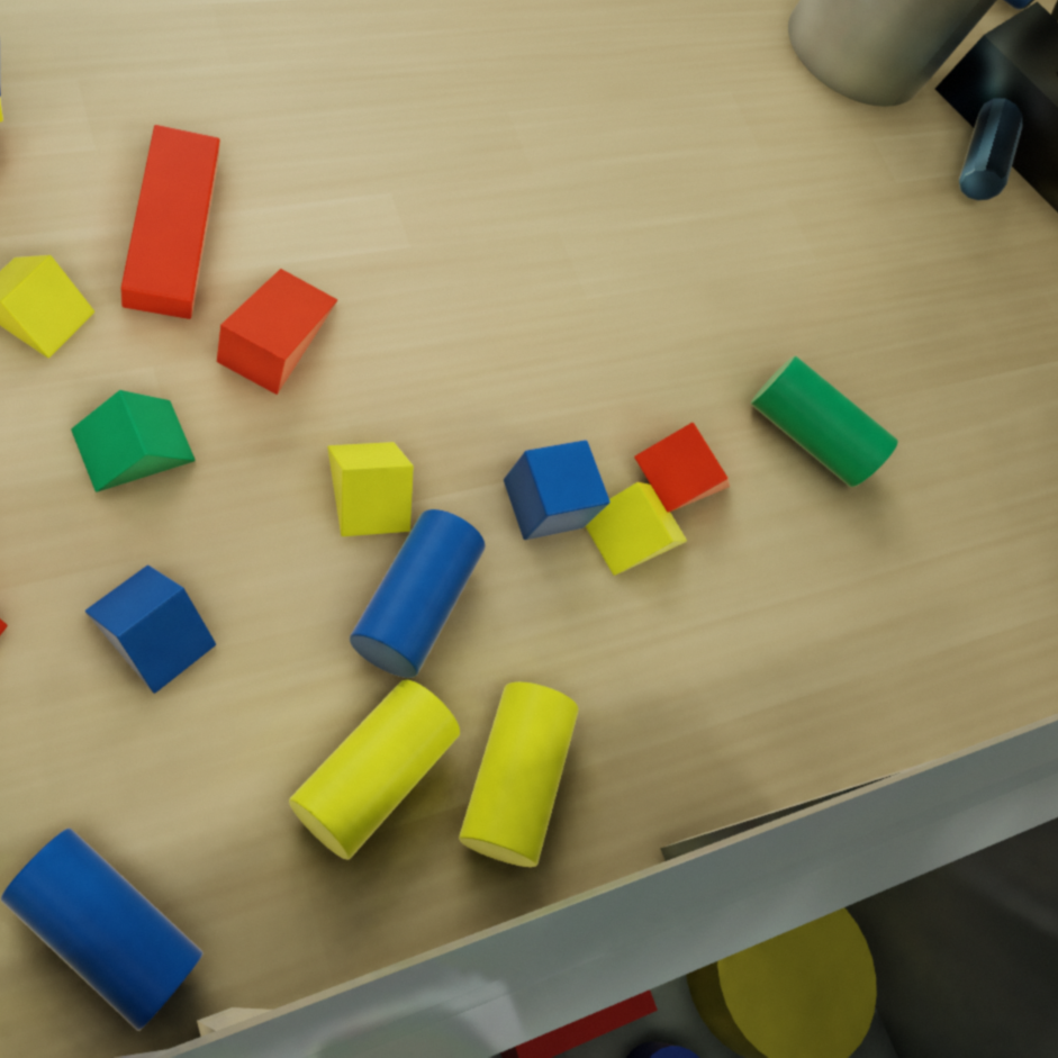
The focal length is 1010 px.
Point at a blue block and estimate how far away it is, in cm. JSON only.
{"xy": [125, 933], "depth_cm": 31.4}
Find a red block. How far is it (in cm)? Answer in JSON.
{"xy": [670, 462], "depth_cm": 44.4}
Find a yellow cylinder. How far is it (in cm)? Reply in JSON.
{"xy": [499, 797], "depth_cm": 35.9}
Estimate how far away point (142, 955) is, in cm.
31.3
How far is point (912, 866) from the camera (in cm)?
22.8
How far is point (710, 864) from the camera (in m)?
0.217
